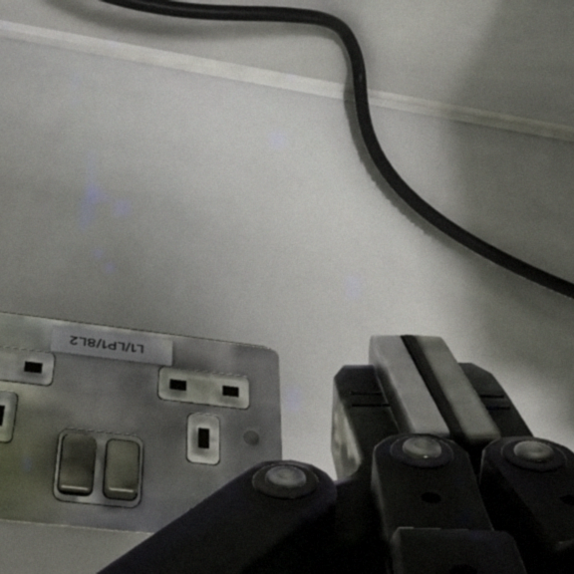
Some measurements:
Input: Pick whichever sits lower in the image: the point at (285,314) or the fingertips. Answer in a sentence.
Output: The fingertips are lower in the image.
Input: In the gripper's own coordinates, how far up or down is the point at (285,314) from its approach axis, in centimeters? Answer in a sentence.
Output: It's 8.6 cm down.
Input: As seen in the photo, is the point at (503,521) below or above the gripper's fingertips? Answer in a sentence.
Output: The point at (503,521) appears below the gripper's fingertips in the photo.
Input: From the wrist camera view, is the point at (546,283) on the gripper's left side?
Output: No
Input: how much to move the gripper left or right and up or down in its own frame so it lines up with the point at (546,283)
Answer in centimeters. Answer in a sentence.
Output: The gripper should go 12.7 cm right and 7.8 cm down.
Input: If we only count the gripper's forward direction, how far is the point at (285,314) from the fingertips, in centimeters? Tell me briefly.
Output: 24.2 cm in the pointing direction.
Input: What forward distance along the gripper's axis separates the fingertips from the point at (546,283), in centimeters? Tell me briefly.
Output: 25.8 cm forward.
